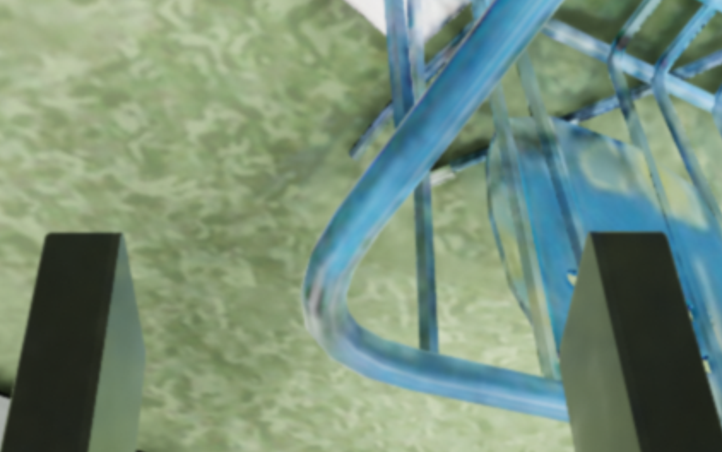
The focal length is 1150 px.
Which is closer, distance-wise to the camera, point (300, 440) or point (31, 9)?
point (31, 9)

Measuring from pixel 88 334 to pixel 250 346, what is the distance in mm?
371

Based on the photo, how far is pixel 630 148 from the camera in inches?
14.54

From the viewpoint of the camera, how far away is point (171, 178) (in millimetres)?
412

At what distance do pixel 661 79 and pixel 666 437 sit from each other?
1.054ft

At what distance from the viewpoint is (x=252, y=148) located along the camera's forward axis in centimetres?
41.0

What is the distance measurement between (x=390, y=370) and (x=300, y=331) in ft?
0.73

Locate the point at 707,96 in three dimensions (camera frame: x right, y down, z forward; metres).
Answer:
(0.125, -0.047, 0.421)

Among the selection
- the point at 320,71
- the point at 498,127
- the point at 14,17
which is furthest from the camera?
the point at 320,71

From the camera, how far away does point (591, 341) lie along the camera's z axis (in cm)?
12.0

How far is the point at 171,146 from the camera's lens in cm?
40.3

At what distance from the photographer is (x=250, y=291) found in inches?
18.00

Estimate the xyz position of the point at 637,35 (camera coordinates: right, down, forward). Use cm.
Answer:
(9.8, -6.8, 41.1)

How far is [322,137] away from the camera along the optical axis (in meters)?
0.41

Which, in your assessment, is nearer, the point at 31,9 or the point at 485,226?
the point at 31,9

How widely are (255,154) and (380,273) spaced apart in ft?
0.27

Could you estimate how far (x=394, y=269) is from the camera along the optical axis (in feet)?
1.52
